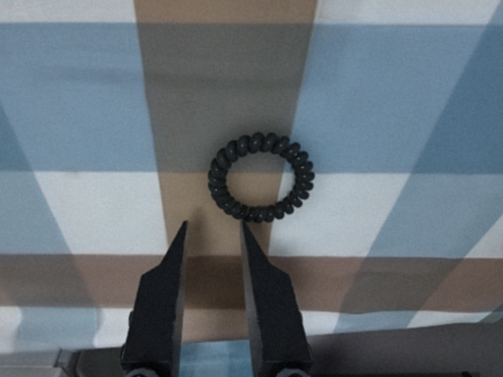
From the fingertips, how far forward (along the gripper axis) is the black coil hair tie @ column 251, row 143, in centimetres? -> 2.1 cm
From the fingertips, how far forward (along the gripper axis) is point column 243, row 108, in centimetres? -> 3.0 cm
From the fingertips, how far forward (along the gripper axis) is point column 462, row 231, in centimetres? -> 2.9 cm
From the fingertips, how far forward (along the gripper axis) is point column 127, row 200, in centimetres? -> 3.1 cm
State whether the black coil hair tie @ column 251, row 143 appears left or right of the gripper. -> right
What's the left-right separation from the fingertips to point column 243, row 108, in centimetres? -> 1.3 cm right
